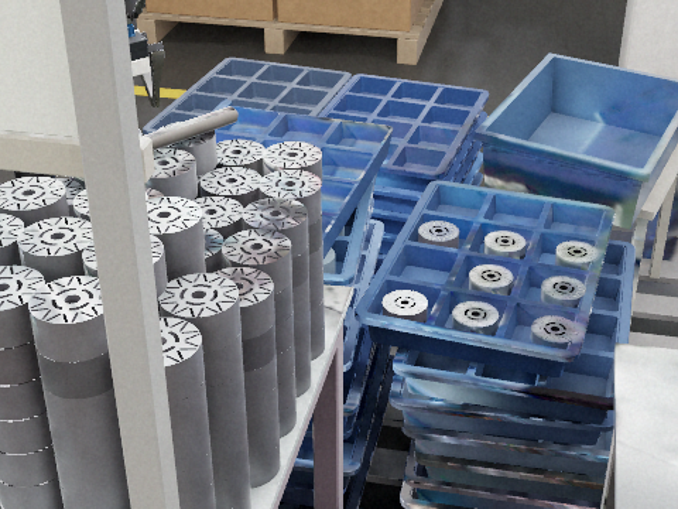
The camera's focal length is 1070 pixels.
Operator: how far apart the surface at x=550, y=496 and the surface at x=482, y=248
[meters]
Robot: Just about 0.47 m.
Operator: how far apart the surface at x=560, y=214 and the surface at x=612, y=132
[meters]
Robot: Just about 0.61 m.
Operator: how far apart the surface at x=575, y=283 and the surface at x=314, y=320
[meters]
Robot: Just about 0.63 m.
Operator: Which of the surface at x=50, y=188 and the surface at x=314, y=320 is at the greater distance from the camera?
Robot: The surface at x=314, y=320, I'd say.
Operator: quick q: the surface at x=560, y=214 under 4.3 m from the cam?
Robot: yep
